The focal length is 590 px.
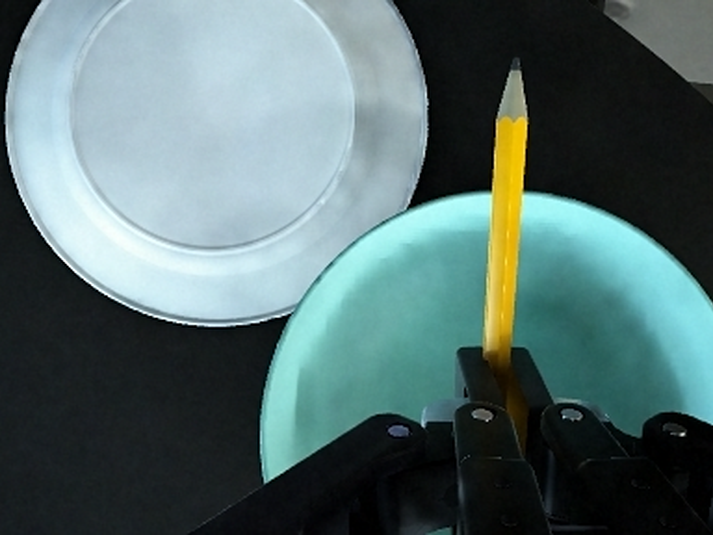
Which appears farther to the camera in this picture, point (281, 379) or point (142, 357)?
point (142, 357)

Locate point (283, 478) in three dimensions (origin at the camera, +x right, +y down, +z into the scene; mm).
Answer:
(-13, 36, 103)

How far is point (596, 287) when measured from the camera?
0.249 meters

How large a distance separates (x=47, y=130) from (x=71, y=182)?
0.088 ft

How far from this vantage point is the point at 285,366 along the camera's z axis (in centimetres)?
21.6

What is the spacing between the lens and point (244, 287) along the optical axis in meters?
0.272

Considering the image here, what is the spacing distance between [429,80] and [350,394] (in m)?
0.150

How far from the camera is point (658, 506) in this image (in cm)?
8.7

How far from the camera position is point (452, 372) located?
10.57 inches

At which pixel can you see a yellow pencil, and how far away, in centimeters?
(502, 281), 14.8 centimeters

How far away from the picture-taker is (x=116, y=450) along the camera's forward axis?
0.278 m

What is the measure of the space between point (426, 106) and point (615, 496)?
8.41 inches

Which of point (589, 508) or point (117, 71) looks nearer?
point (589, 508)

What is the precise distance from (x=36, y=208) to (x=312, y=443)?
0.165m

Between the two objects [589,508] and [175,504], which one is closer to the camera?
[589,508]

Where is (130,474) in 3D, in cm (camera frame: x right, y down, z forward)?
(-10.2, 9.4, 27.8)

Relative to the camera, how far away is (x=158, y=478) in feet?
0.909

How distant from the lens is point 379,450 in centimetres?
11.2
